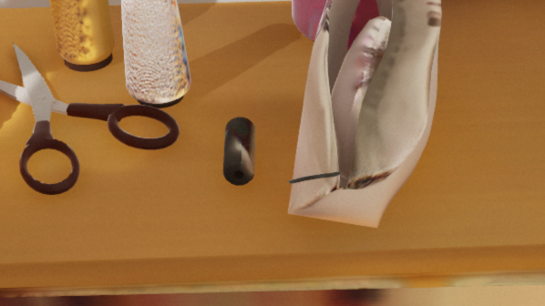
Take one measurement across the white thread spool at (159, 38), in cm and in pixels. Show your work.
Physical span ≈ 3.8 cm
Opposite edges: (123, 41), (183, 37)
Span in pixels = √((183 - 123)² + (41 - 37)²) = 60 px
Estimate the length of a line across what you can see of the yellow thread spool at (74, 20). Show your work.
Physical span ≈ 4.0 cm
Opposite edges: (52, 24), (111, 14)
Span in pixels = √((111 - 52)² + (24 - 14)²) = 60 px
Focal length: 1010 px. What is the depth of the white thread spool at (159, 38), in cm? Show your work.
Distance from the camera = focal length × physical span / span in pixels = 1010 × 3.8 / 60 = 64.0 cm
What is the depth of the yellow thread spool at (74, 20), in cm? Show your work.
Distance from the camera = focal length × physical span / span in pixels = 1010 × 4.0 / 60 = 67.3 cm
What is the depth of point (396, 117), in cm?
52.4
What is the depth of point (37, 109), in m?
0.652
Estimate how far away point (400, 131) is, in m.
0.522
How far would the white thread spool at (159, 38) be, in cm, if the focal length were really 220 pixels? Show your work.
Distance from the camera = focal length × physical span / span in pixels = 220 × 3.8 / 60 = 13.9 cm
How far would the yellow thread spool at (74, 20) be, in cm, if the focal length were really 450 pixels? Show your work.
Distance from the camera = focal length × physical span / span in pixels = 450 × 4.0 / 60 = 30.0 cm
